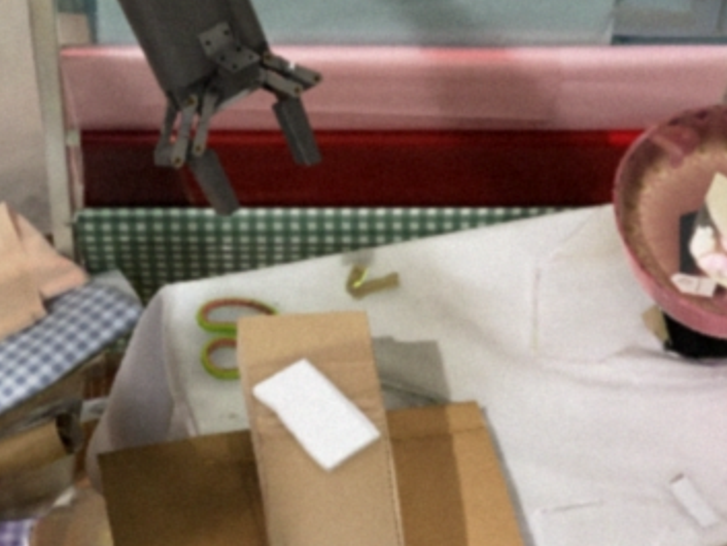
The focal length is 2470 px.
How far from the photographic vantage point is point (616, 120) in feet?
8.773

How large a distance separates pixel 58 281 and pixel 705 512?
3.251 ft

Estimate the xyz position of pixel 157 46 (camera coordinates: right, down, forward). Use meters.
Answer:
(-0.157, -0.173, 1.895)

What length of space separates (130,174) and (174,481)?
762 mm

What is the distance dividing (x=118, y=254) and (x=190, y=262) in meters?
0.083

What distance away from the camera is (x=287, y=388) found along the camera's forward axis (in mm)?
1961

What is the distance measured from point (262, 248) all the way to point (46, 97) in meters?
0.345

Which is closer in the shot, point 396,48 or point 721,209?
point 721,209

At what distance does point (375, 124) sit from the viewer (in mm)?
2674

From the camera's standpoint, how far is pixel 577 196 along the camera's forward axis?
9.127ft

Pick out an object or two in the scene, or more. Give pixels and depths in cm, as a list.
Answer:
- long cardboard box (316, 507): 190.2 cm
- blue checkered sheet (95, 314): 274.0 cm

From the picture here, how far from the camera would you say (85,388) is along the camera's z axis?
295.2 centimetres

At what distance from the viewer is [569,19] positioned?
2.545m

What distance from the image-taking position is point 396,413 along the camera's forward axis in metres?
2.098

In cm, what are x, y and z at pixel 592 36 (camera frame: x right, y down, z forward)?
(23.7, -24.6, 257.0)

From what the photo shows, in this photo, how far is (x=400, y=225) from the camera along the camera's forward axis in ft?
9.155
